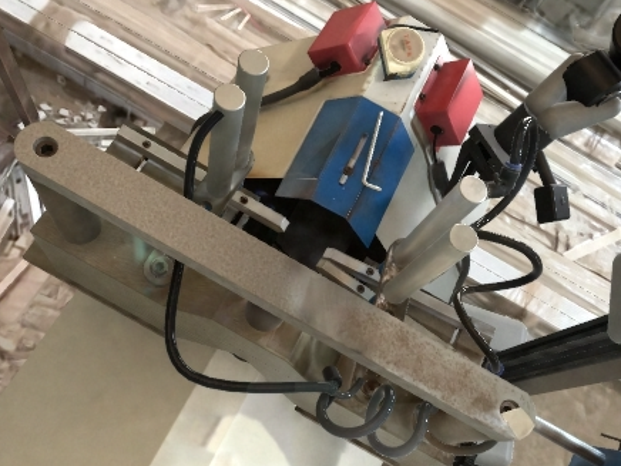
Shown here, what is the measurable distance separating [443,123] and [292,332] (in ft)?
1.490

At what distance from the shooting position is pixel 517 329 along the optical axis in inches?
66.62

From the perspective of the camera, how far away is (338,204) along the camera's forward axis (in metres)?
0.715

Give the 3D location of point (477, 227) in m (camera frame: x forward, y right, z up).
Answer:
(0.542, 0.165, 0.004)

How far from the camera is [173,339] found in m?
0.414

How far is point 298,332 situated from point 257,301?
0.101 meters

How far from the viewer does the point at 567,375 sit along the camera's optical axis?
3.962 ft

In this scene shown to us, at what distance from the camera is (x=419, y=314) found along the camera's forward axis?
0.747 meters

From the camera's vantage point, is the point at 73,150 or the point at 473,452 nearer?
the point at 73,150

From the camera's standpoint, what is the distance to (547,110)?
62.4 cm

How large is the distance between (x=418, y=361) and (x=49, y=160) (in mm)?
328

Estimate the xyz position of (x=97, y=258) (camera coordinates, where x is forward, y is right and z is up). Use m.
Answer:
(0.551, -0.219, -0.027)

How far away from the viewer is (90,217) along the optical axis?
0.518m

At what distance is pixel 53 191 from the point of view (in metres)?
0.447

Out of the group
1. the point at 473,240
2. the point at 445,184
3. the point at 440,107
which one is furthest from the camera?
the point at 445,184

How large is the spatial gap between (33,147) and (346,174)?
1.327 feet

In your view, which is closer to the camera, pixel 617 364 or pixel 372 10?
pixel 372 10
